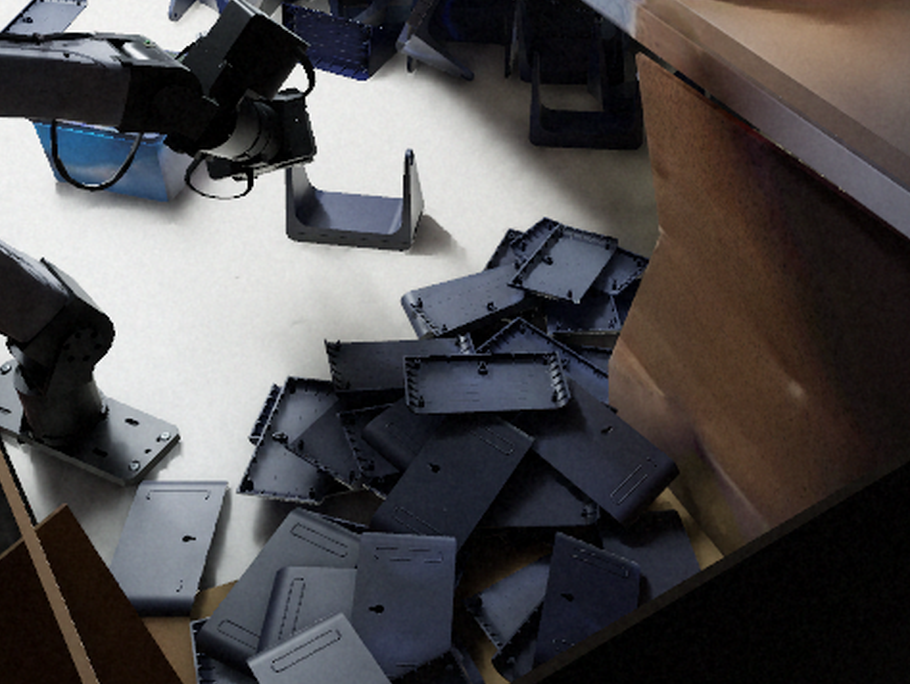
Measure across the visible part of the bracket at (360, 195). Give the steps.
Actual size ≈ 14.5 cm
Opposite edges: (284, 195), (422, 195)
Size in the image = 422 − 284 = 138 px
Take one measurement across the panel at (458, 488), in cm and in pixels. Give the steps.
Actual size ≈ 7.3 cm
Opposite edges: (415, 459), (487, 509)
Size in the image = √((487 − 415)² + (509 − 459)²) = 88 px
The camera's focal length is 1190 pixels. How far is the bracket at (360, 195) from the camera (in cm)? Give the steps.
Distance from the camera = focal length × actual size ÷ size in the image = 1190 × 14.5 ÷ 138 = 125.0 cm
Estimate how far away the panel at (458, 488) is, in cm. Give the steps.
Distance from the camera = focal length × actual size ÷ size in the image = 1190 × 7.3 ÷ 88 = 98.7 cm
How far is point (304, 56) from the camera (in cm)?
100.1
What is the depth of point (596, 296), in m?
1.225
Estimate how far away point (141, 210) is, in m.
1.316
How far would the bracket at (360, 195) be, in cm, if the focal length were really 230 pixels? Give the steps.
Distance from the camera = focal length × actual size ÷ size in the image = 230 × 14.5 ÷ 138 = 24.2 cm
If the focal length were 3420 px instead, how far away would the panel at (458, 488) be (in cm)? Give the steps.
Distance from the camera = focal length × actual size ÷ size in the image = 3420 × 7.3 ÷ 88 = 283.7 cm
